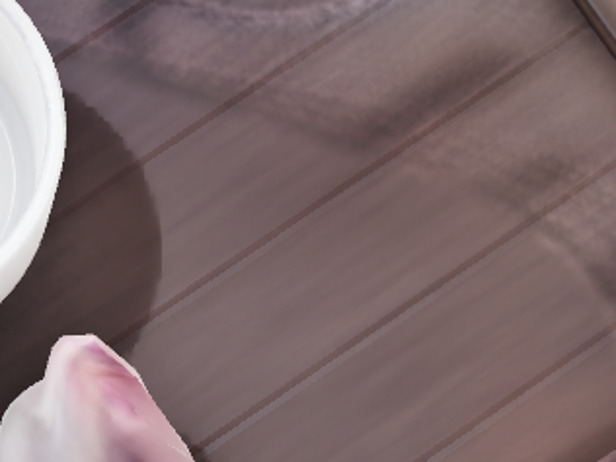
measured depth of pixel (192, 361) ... 69.5 centimetres
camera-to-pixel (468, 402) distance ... 69.9 centimetres
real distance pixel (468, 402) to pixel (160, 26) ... 10.3 centimetres
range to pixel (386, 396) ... 69.8 centimetres
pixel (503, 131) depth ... 71.2 centimetres
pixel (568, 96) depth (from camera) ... 71.5 centimetres
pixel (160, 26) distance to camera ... 70.9 centimetres
